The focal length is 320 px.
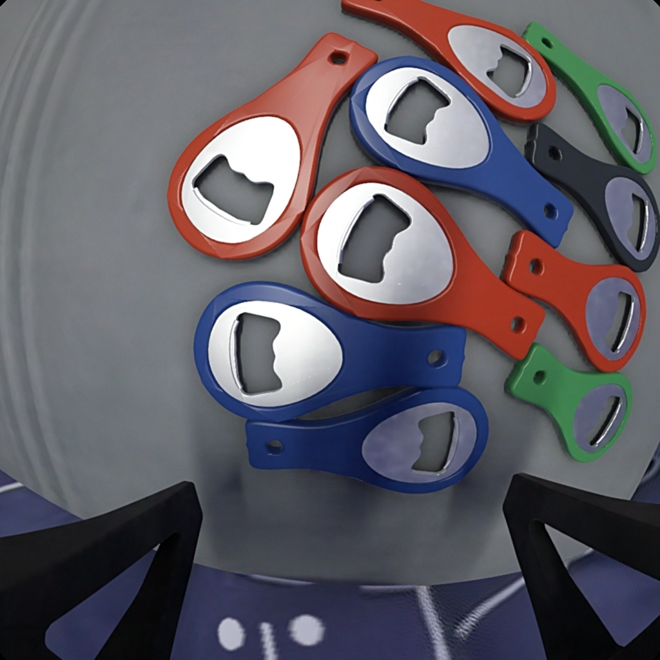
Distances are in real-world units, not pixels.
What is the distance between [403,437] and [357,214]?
0.079 metres

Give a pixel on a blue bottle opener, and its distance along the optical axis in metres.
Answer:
[381, 436], 0.111 metres

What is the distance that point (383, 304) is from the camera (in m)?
0.100

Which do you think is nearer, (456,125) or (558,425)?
(456,125)

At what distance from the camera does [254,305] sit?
0.101 m

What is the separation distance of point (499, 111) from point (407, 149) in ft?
0.143

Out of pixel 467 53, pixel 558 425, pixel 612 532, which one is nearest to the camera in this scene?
pixel 612 532

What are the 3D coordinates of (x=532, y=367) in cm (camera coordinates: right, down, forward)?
(7.8, 1.4, 10.5)

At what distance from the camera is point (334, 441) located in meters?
0.110

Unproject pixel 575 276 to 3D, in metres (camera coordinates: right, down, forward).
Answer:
(0.096, -0.021, 0.098)

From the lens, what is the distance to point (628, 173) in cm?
8.7

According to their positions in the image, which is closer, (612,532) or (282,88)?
(612,532)

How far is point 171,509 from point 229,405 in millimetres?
50

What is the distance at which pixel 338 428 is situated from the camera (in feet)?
0.357

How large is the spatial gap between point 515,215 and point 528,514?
9.8cm

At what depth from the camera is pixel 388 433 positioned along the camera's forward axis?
0.110 meters

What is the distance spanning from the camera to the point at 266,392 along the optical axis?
0.108 metres

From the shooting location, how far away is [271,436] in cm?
10.9

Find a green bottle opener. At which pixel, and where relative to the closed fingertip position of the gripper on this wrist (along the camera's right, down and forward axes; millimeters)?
(575,402), offset (101, -15, 33)

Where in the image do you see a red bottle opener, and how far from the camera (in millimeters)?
(456, 40), 79 millimeters
